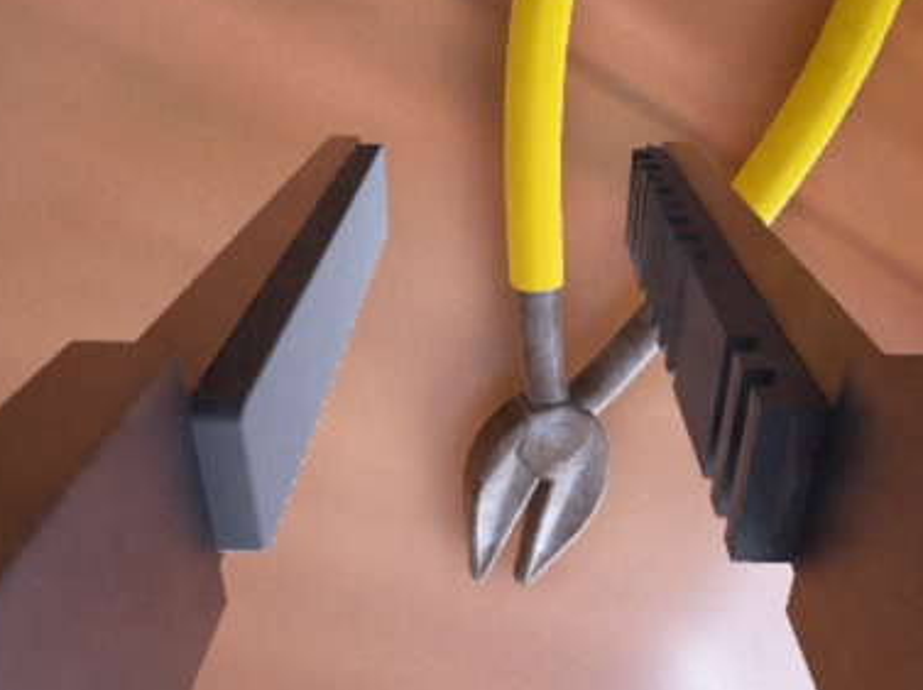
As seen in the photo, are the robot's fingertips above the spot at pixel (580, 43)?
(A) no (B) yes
(A) no
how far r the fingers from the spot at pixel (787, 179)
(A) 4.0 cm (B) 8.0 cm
(B) 8.0 cm
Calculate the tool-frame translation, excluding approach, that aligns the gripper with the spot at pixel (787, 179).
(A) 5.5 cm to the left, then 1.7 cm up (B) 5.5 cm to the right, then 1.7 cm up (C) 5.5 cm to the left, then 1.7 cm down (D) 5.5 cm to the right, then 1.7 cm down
(D) 5.5 cm to the right, then 1.7 cm down
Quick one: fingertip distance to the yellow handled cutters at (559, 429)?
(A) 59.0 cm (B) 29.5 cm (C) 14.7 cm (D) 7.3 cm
(D) 7.3 cm
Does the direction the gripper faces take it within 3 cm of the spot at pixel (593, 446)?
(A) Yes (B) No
(B) No
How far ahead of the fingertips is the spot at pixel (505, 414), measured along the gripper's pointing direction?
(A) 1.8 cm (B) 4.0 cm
(B) 4.0 cm
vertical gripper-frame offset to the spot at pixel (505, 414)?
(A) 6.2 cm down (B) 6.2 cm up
(A) 6.2 cm down
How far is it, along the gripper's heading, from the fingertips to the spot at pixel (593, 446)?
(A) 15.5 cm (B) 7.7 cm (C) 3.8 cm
(C) 3.8 cm
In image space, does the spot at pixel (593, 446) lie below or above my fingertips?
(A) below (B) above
(A) below
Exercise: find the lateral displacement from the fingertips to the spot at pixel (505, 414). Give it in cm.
0.1 cm to the left
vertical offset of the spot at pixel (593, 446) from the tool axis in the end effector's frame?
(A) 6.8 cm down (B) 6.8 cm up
(A) 6.8 cm down
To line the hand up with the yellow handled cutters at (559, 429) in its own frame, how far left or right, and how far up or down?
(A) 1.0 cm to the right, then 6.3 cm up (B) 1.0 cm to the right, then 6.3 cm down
(B) 1.0 cm to the right, then 6.3 cm down
